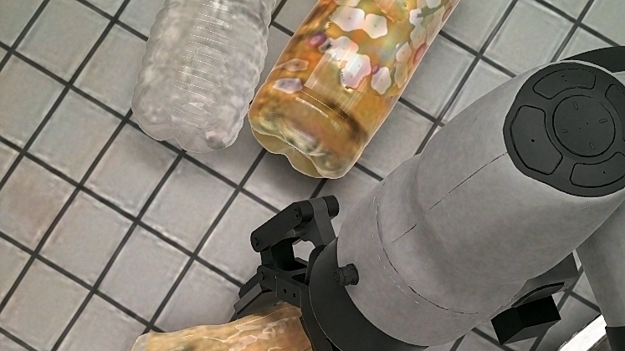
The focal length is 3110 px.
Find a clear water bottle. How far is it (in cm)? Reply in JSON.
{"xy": [227, 46], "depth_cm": 173.1}
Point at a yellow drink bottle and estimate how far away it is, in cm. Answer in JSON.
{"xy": [325, 70], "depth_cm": 172.3}
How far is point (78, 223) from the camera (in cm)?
176.7
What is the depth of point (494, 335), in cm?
175.7
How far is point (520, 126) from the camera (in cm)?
145.7
